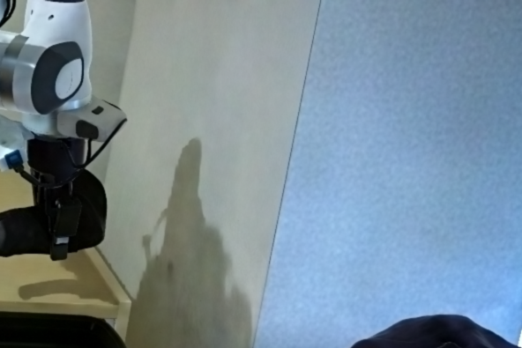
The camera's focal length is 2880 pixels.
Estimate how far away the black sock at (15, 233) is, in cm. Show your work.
Real size ~ 6.0 cm
Opposite edges: (14, 208), (17, 254)
Apparent size = sqrt((17 - 14)**2 + (254 - 208)**2) = 46 px
Depth = focal length * real size / apparent size = 2880 * 6.0 / 46 = 375.7 cm
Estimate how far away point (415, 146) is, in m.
3.528
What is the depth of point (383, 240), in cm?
356.9
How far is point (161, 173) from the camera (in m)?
4.031
